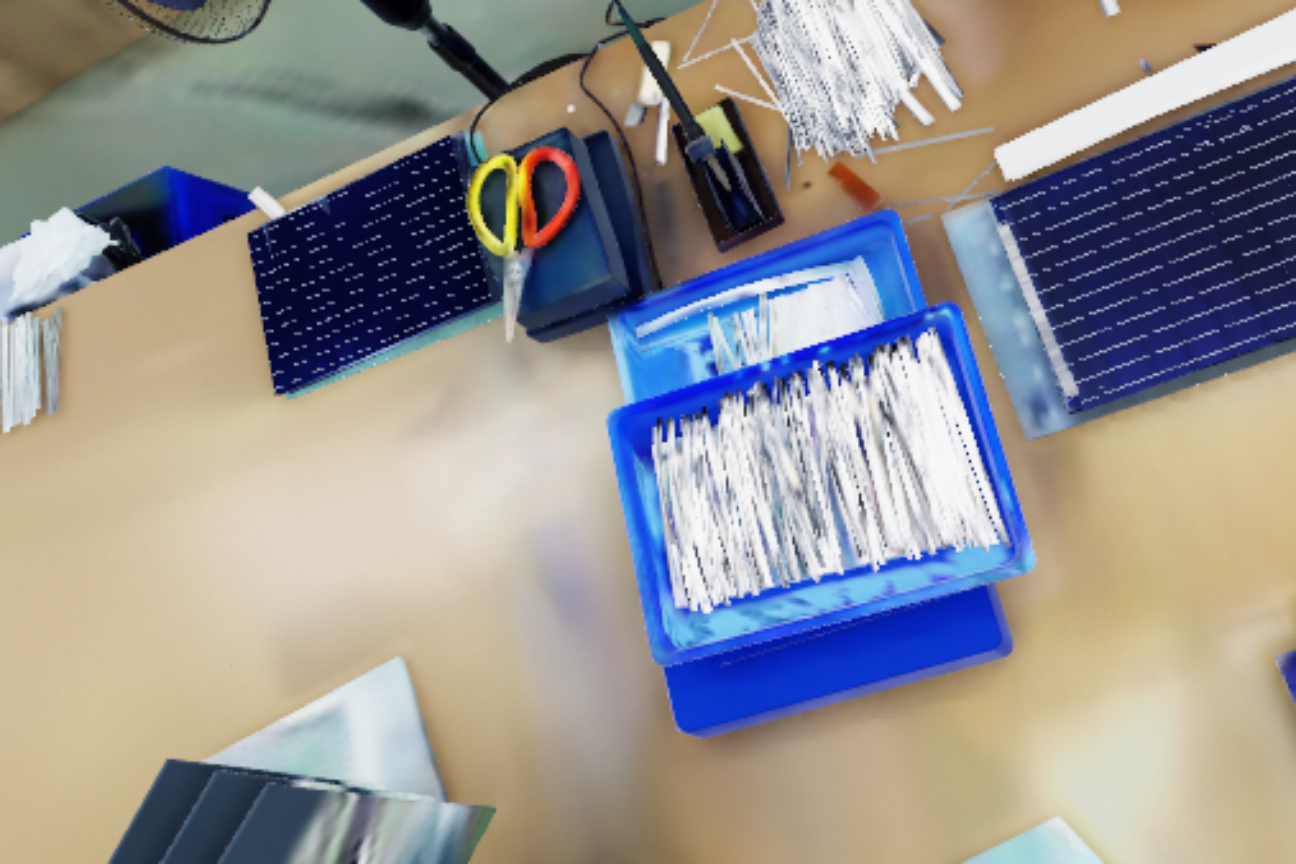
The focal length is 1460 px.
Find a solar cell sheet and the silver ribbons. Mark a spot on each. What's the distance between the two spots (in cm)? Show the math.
Solar cell sheet: at (1133, 295), depth ≈ 125.5 cm
Silver ribbons: at (911, 497), depth ≈ 121.9 cm
Gap across the image ≈ 26.1 cm
Depth gap = 125.5 - 121.9 = 3.6 cm
Straight-line distance = √(gap across the image² + depth gap²) = √(26.1² + 3.6²) = 26.3 cm
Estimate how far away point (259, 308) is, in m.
1.68
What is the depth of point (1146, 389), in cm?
125.3
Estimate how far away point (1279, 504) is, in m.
1.19
